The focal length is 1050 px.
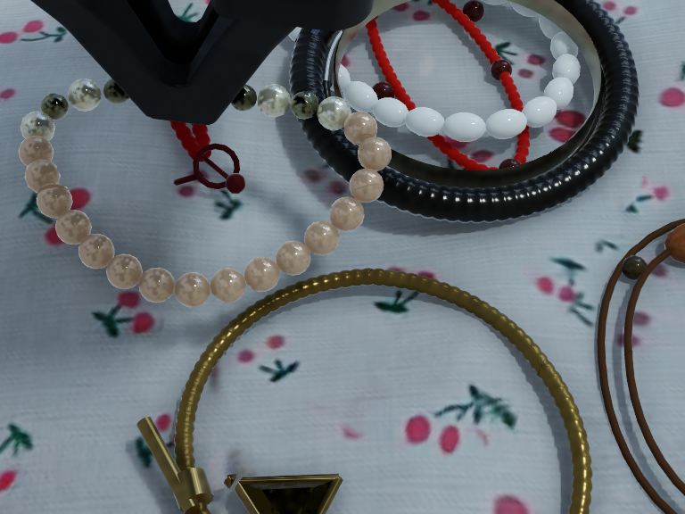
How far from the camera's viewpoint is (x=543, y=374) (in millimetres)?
196

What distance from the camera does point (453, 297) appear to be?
0.210m

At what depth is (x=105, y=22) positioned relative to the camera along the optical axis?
18.2cm

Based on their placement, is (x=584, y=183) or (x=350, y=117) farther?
(x=584, y=183)

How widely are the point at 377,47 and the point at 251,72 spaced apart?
73 mm

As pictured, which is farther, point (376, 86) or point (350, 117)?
point (376, 86)

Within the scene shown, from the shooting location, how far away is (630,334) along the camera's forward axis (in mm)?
204

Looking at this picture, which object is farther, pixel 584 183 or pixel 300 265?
pixel 584 183

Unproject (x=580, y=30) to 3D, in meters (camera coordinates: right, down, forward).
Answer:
(0.056, -0.053, 0.248)

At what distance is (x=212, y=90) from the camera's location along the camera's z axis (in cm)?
20.1

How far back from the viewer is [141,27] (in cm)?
19.4

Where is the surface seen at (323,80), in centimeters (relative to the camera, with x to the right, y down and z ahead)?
(-0.4, -4.1, 24.5)

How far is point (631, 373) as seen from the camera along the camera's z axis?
0.198 meters

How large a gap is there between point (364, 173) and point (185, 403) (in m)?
0.055

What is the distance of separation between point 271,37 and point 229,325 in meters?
0.060

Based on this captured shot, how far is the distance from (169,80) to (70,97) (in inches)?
1.03

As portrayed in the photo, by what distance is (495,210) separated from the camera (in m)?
0.221
